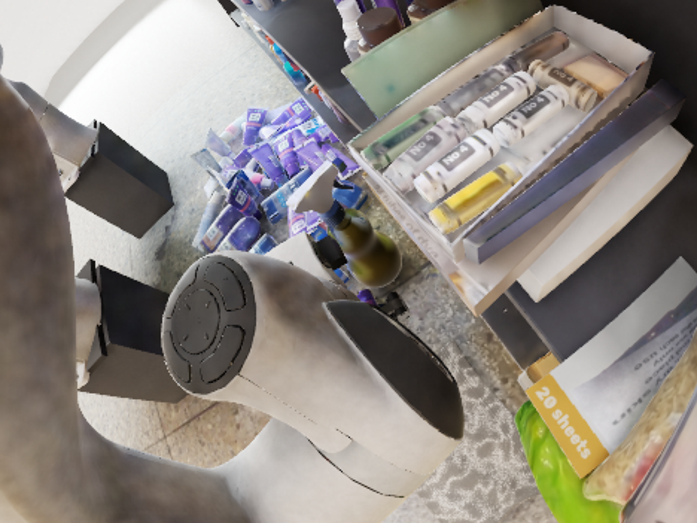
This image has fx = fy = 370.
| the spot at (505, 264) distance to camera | 8 in |
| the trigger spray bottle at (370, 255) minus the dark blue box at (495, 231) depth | 12 in |
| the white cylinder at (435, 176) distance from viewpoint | 8 in |
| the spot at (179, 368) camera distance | 7 in |
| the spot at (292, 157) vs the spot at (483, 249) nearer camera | the spot at (483, 249) |
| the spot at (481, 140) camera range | 8 in |
